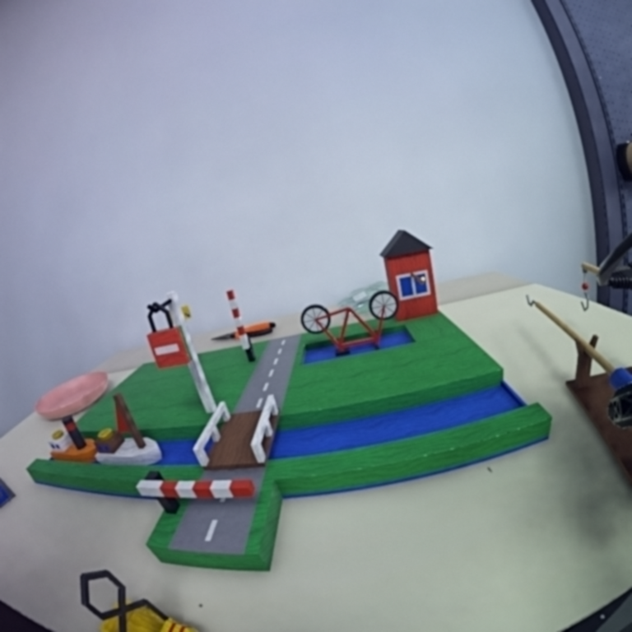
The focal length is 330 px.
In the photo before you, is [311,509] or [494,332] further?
[494,332]

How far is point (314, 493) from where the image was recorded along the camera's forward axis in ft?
0.782

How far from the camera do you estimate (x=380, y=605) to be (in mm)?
135

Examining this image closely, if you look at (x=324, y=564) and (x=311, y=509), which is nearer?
(x=324, y=564)

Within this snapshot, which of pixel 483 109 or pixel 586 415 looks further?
pixel 483 109

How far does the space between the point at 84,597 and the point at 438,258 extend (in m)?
0.898

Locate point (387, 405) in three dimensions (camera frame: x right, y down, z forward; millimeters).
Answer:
(73, 92, 322)

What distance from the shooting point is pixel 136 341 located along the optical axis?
903 millimetres

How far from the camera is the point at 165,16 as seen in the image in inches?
24.32

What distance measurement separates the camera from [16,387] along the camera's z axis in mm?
1009

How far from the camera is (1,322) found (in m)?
0.922

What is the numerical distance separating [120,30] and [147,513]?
1.259 meters

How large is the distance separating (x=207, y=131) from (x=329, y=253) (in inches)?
18.41

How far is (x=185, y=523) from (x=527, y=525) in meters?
0.244

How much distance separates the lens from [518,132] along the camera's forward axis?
70.2 centimetres

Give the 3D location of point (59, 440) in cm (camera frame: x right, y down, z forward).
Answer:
(-33.9, 16.5, 31.5)

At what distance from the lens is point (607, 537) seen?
0.112m
